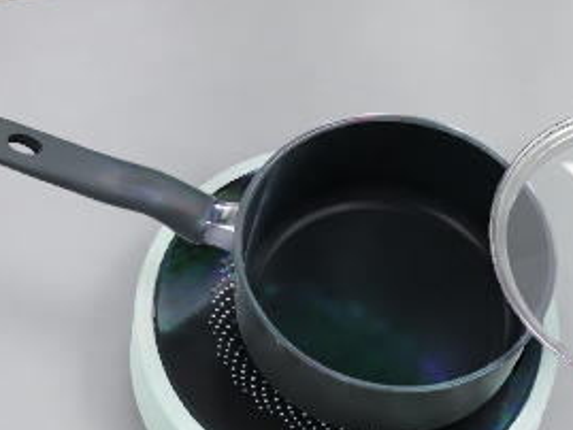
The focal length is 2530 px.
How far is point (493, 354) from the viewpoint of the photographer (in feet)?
5.20

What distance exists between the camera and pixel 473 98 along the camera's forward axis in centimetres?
178.1

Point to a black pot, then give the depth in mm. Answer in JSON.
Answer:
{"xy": [407, 322], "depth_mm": 1592}

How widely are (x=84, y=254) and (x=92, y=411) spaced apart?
118 mm

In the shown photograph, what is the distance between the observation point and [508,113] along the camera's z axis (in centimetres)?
177.7

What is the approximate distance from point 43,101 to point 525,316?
1.438 feet

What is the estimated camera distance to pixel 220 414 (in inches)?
60.93

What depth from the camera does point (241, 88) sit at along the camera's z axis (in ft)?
5.80

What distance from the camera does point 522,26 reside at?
1.82 meters

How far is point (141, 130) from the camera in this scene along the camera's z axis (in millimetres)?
1740

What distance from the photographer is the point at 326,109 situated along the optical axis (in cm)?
176.4

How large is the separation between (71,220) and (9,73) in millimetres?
126

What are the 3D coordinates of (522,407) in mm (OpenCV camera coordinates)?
(147, 120, 1570)

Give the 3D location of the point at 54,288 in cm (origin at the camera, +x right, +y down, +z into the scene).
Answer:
(-15.3, 4.8, 166.7)

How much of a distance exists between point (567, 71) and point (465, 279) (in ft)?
0.83
